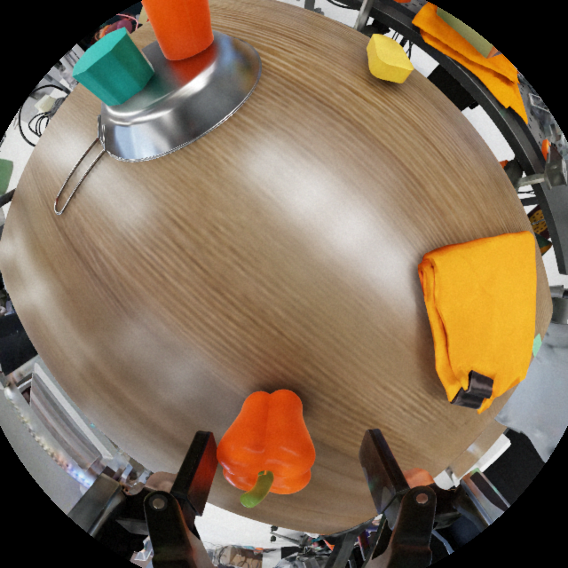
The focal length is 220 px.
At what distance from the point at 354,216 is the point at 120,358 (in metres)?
0.181

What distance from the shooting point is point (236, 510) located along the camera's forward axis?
0.144 meters

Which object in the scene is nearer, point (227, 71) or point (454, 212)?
point (227, 71)

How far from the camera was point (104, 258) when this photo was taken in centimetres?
11.1

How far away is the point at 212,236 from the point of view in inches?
4.41

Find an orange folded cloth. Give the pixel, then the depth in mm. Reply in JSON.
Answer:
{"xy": [473, 311], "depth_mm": 103}

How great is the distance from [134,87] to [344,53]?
15.1cm

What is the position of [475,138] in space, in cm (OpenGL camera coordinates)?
(16.3, 12.4, -10.4)

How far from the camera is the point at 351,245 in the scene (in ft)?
0.374

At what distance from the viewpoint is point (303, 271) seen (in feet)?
0.378

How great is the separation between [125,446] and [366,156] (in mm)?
313

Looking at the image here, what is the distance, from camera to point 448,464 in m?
0.146

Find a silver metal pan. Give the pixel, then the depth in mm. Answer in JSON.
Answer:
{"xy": [179, 90], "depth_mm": 78}

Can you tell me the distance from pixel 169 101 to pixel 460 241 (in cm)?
20.2

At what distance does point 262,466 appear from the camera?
71mm

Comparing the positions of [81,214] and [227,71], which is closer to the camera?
[227,71]

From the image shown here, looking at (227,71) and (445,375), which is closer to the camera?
(227,71)

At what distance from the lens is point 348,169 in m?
0.109

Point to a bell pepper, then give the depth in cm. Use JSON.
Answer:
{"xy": [245, 452], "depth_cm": 7.0}

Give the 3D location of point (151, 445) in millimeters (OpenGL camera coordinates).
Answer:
(-117, -142, -130)
